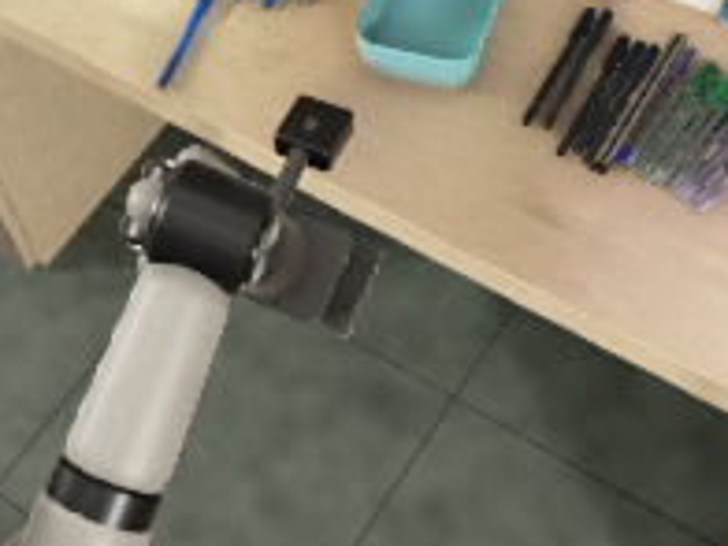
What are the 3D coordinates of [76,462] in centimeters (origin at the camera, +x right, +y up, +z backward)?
(-15.8, -10.4, -61.8)

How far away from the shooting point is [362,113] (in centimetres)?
109.8

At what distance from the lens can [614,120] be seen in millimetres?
1077

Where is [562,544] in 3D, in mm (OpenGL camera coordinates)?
(272, -380, -1647)

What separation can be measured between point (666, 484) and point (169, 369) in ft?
4.004

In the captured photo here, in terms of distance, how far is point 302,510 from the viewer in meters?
1.670

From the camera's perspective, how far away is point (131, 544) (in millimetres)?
620

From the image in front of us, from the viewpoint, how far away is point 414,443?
5.646 feet

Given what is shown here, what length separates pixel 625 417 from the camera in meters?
1.740

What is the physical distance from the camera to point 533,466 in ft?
5.589

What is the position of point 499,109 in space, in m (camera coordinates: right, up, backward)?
(0.121, 0.149, -1.098)

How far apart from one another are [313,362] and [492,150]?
77.8 centimetres

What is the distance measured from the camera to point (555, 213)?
1.041 m

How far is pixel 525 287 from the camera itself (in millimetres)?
1011
